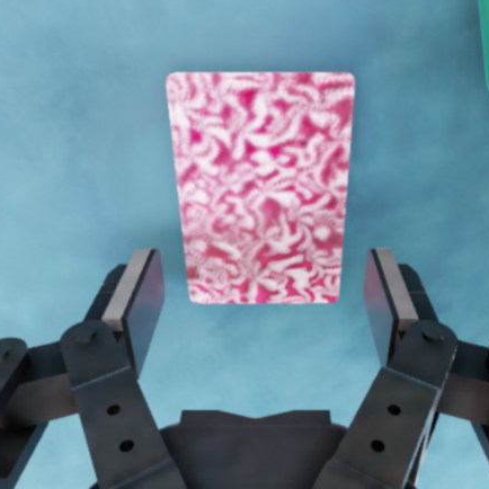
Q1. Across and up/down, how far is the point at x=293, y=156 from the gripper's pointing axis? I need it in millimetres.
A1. 10 millimetres right and 37 millimetres up

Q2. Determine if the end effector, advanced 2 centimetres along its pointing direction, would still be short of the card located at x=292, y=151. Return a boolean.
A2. false

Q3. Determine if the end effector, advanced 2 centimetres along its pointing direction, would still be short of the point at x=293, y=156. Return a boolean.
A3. false

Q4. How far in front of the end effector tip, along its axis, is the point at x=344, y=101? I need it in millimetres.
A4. around 10 millimetres

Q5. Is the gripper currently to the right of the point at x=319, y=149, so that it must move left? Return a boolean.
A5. false

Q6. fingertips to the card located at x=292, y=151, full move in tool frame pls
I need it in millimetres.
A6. 9 millimetres right, 39 millimetres up and 10 millimetres forward

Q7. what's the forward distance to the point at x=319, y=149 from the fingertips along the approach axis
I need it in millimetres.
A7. around 10 millimetres

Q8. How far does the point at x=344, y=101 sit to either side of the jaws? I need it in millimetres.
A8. 25 millimetres right

